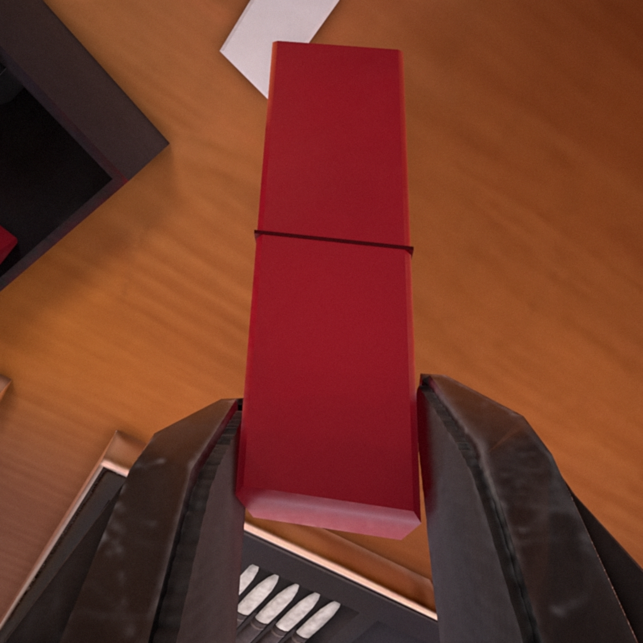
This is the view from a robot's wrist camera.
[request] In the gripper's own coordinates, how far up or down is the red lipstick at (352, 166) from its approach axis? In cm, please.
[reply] up: 3.0
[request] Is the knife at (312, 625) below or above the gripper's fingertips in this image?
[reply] below
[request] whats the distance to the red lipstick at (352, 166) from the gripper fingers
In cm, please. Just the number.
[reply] 3.5
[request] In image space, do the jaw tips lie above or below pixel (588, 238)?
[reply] below
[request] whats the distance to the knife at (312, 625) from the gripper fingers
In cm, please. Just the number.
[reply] 25.9
